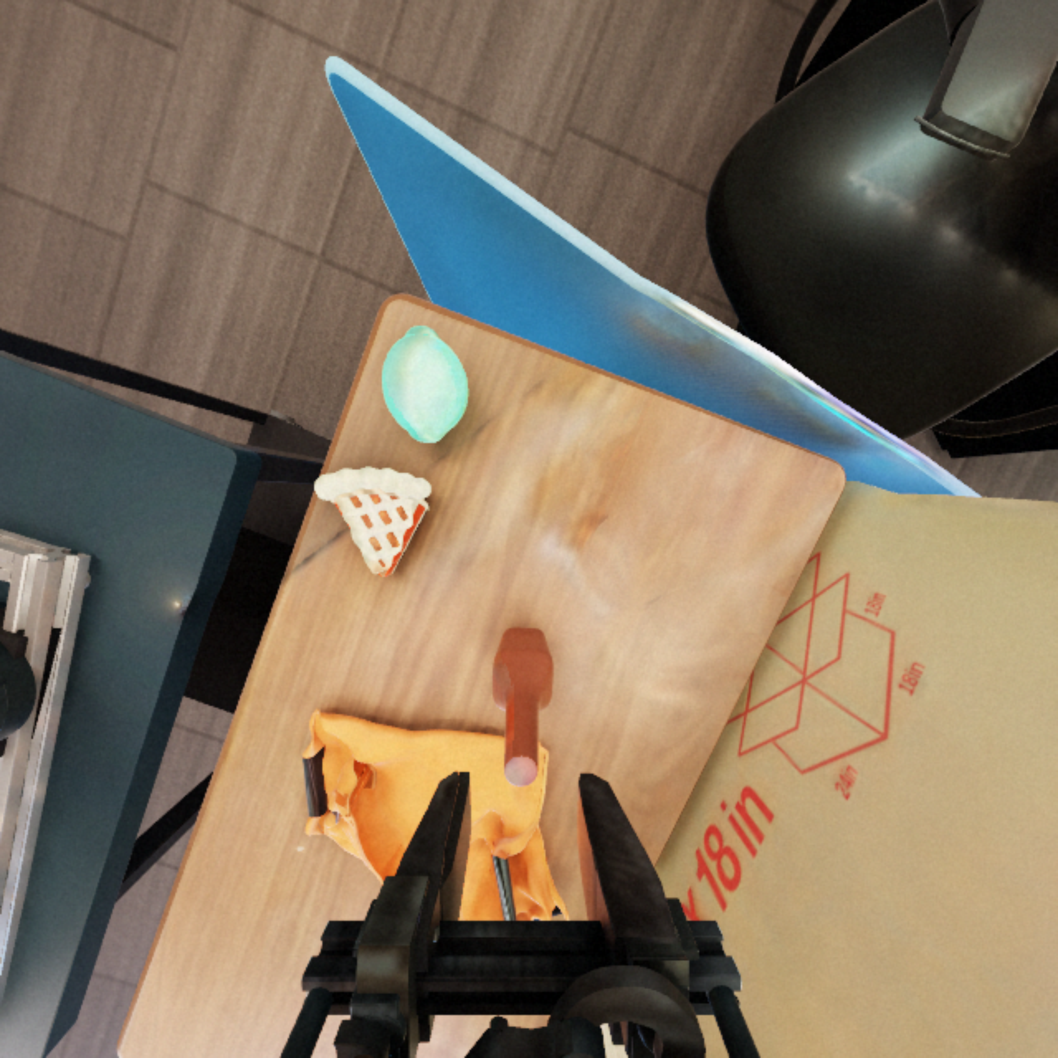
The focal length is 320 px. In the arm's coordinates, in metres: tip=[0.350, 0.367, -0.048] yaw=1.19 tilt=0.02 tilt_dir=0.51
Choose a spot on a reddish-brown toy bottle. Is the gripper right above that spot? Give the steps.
Reddish-brown toy bottle: at (533, 676)
Going straight down, the gripper lands at: (524, 779)
Gap right in the image ≈ 0.005 m
Gap up in the image ≈ 0.014 m
Image right, in the arm's axes = (cos(yaw), sin(yaw)) = (cos(1.19), sin(1.19)) = (0.372, 0.928)
Image up, in the arm's axes = (-sin(yaw), cos(yaw)) = (-0.928, 0.372)
Move = gap right × image right + gap up × image up = 0.005 × (0.372, 0.928) + 0.014 × (-0.928, 0.372) = (-0.011, 0.010) m
New position = tip + move = (0.350, 0.367) + (-0.011, 0.010) = (0.339, 0.377) m
Distance to move = √((-0.011)² + 0.010²) = 0.015 m
Lined up (within 0.02 m)? 0.015 < 0.02, so yes
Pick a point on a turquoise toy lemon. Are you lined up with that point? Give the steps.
Turquoise toy lemon: at (433, 376)
Going straight down, the gripper lands at: (524, 779)
Gap right in the image ≈ -0.047 m
Gap up in the image ≈ 0.173 m
Image right, in the arm's axes = (cos(yaw), sin(yaw)) = (cos(1.19), sin(1.19)) = (0.372, 0.928)
Image up, in the arm's axes = (-sin(yaw), cos(yaw)) = (-0.928, 0.372)
Move = gap right × image right + gap up × image up = -0.047 × (0.372, 0.928) + 0.173 × (-0.928, 0.372) = (-0.178, 0.021) m
New position = tip + move = (0.350, 0.367) + (-0.178, 0.021) = (0.172, 0.388) m
Distance to move = √((-0.178)² + 0.021²) = 0.179 m
Lined up (within 0.02 m)? 0.179 ≥ 0.02, so no
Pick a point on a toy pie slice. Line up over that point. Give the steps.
Toy pie slice: at (387, 501)
Going straight down, the gripper lands at: (524, 779)
Gap right in the image ≈ -0.084 m
Gap up in the image ≈ 0.107 m
Image right, in the arm's axes = (cos(yaw), sin(yaw)) = (cos(1.19), sin(1.19)) = (0.372, 0.928)
Image up, in the arm's axes = (-sin(yaw), cos(yaw)) = (-0.928, 0.372)
Move = gap right × image right + gap up × image up = -0.084 × (0.372, 0.928) + 0.107 × (-0.928, 0.372) = (-0.131, -0.038) m
New position = tip + move = (0.350, 0.367) + (-0.131, -0.038) = (0.219, 0.329) m
Distance to move = √((-0.131)² + (-0.038)²) = 0.136 m
Lined up before the move (within 0.02 m)? 0.136 ≥ 0.02, so no
